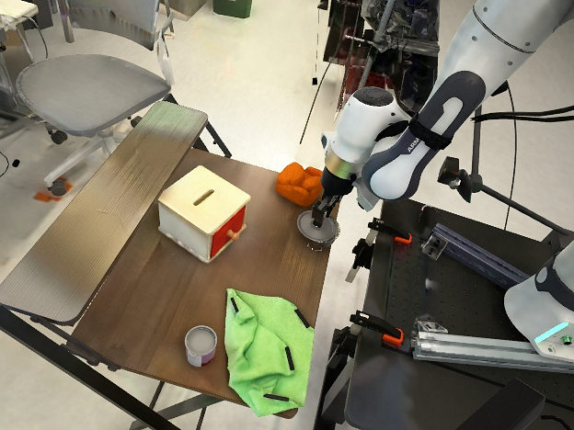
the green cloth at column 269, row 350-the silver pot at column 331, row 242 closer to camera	the green cloth
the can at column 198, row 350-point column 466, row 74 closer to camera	point column 466, row 74
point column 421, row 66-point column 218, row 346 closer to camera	point column 218, row 346
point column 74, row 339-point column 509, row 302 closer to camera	point column 74, row 339
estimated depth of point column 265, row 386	79.6 cm
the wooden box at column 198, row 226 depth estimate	88.5 cm
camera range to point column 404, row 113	77.4 cm
